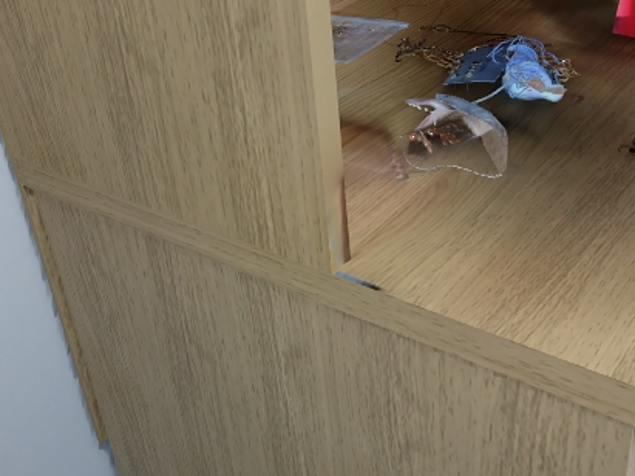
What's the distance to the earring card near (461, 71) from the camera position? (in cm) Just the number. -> 69.6
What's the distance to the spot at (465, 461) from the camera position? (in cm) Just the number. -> 51.5
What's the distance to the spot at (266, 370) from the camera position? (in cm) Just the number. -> 59.9
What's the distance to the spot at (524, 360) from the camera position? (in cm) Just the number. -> 44.2
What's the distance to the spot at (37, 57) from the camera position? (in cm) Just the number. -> 57.8
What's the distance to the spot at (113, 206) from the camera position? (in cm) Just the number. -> 61.1
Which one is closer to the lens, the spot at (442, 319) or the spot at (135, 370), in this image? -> spot at (442, 319)
